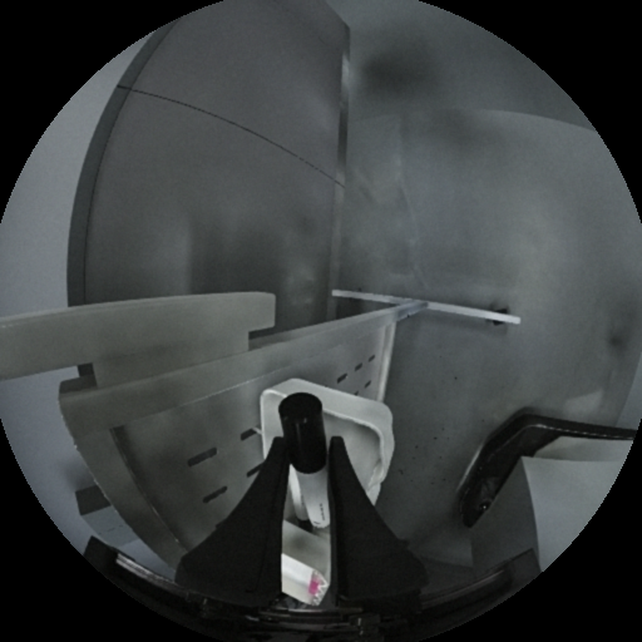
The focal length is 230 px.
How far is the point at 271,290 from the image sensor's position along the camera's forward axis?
0.56 metres

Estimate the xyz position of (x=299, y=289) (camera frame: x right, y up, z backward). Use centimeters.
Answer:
(-6.2, 9.0, -64.4)

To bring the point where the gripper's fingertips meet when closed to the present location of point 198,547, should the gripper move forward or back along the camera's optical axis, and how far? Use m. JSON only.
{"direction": "back", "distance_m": 0.060}

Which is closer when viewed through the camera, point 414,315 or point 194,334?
point 194,334

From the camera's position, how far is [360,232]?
2.443ft

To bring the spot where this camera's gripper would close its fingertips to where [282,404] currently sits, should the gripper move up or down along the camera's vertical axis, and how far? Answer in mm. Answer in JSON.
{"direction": "up", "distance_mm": 28}

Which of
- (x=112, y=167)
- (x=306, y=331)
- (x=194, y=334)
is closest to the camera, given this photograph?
(x=194, y=334)

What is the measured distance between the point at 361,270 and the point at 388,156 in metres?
0.43

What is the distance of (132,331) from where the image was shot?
2.64 inches

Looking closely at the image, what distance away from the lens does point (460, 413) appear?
0.61 meters

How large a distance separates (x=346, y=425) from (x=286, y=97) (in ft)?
2.52

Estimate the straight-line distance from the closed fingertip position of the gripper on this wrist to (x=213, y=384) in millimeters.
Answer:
54

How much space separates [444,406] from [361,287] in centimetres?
49.1

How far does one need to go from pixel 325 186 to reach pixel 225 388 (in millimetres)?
725

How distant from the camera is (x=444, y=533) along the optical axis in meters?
0.63

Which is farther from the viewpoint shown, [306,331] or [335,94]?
[335,94]

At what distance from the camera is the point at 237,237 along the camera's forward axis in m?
0.45

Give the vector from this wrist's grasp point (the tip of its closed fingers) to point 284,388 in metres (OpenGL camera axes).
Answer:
(-0.017, 0.017, -0.042)

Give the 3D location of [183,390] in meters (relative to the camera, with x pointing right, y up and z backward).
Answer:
(-0.061, -0.031, -0.087)

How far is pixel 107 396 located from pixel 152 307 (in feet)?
0.13

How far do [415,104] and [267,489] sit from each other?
1033 mm

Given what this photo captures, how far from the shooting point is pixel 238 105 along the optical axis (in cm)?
33.9

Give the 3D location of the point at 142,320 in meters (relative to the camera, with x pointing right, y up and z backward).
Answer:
(-0.069, 0.000, -0.070)

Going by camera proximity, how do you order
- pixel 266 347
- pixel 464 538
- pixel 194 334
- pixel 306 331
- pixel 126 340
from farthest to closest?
pixel 464 538 → pixel 306 331 → pixel 266 347 → pixel 194 334 → pixel 126 340

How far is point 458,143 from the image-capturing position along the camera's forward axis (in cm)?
49.3

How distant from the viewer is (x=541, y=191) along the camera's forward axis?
14.85 inches

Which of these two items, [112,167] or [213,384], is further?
[112,167]
